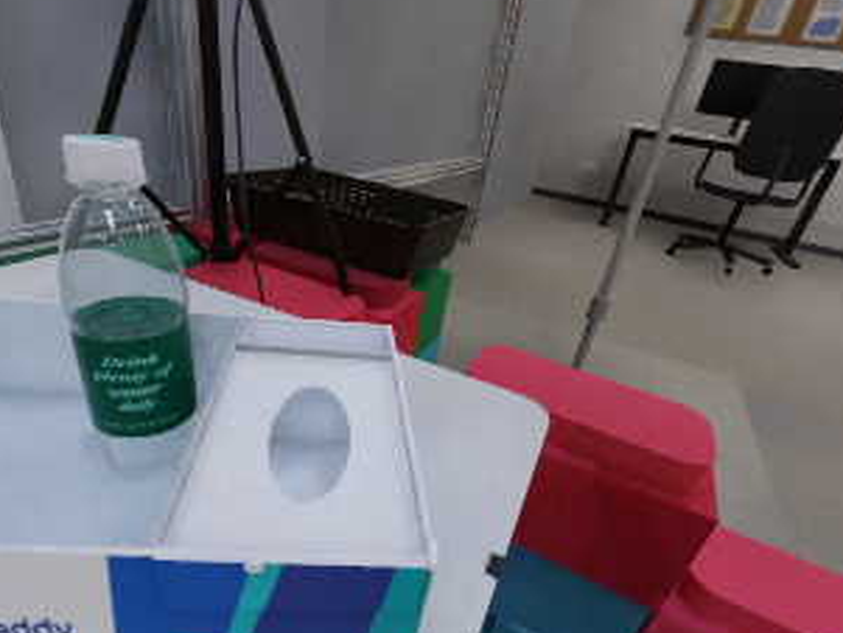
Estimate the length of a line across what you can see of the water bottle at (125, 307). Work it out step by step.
Actual size ≈ 16.7 cm
Edge pixels: (100, 179), (159, 473)
Size in pixels = √((159 - 100)² + (473 - 179)²) = 300 px
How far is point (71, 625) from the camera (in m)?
0.186
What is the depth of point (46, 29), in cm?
68.9
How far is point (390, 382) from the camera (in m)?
0.296
